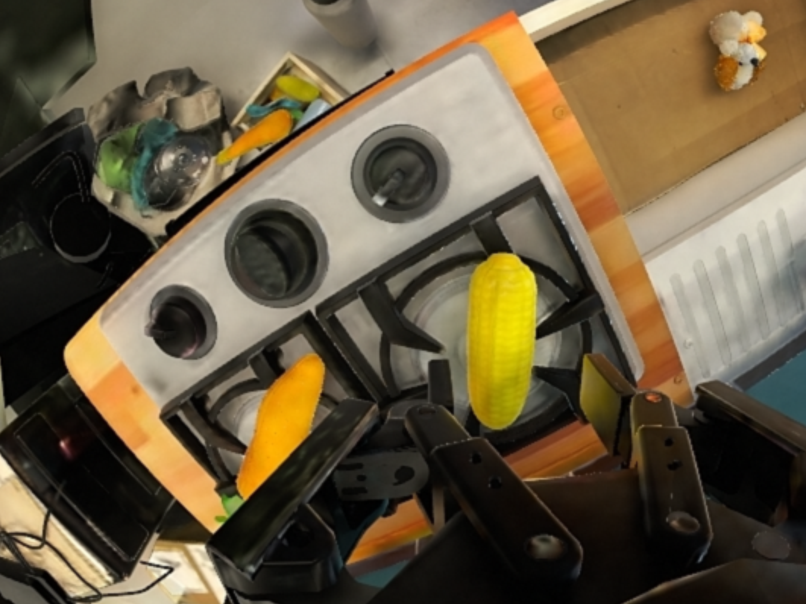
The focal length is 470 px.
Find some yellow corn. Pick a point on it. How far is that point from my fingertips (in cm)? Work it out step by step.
Where the fingertips would meet: pixel (515, 378), depth ≈ 16.9 cm
Yellow corn: pixel (492, 393), depth ≈ 21.5 cm
Forward = object depth - fingertip depth = 21.5 - 16.9 = 4.6 cm
Right of the fingertips ≈ -0.5 cm
Down from the fingertips ≈ 1.4 cm
Distance = √(forward² + right² + down²) = √(4.6² + (-0.5)² + 1.4²) = 4.8 cm
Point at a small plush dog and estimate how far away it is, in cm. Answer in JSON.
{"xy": [736, 44], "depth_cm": 26.5}
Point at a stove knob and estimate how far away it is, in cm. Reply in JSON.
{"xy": [263, 249], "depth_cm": 21.1}
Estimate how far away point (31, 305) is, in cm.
52.4
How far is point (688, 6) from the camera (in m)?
0.27
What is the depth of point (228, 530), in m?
0.07
